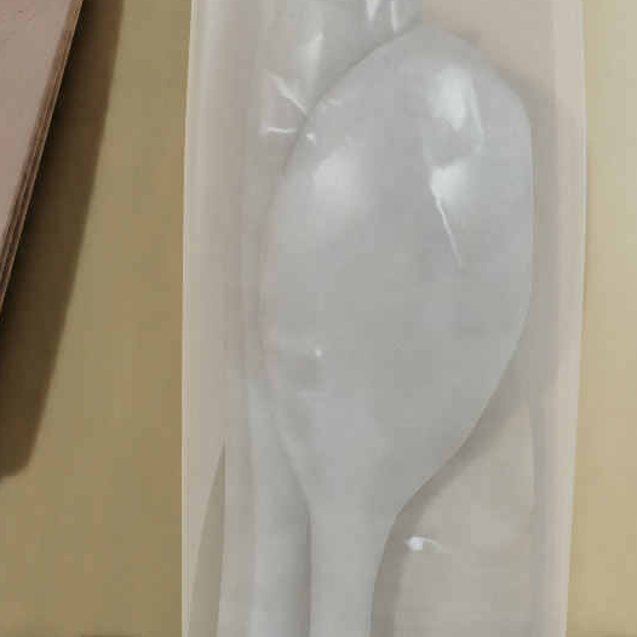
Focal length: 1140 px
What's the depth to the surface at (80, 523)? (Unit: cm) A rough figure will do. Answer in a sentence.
The z-distance from the camera to the surface at (80, 523) is 15 centimeters.
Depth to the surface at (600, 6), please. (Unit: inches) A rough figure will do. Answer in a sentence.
In camera coordinates, the surface at (600, 6) has a depth of 6 inches.
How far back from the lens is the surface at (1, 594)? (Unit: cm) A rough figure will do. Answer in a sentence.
The surface at (1, 594) has a depth from the camera of 16 centimeters.
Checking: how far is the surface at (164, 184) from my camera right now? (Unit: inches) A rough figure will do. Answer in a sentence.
Seen from the camera, the surface at (164, 184) lies at a depth of 6 inches.
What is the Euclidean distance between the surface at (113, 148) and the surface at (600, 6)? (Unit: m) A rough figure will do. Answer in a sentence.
A straight line from the surface at (113, 148) to the surface at (600, 6) would be 0.06 meters long.
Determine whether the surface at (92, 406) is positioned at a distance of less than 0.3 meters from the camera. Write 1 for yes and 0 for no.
1
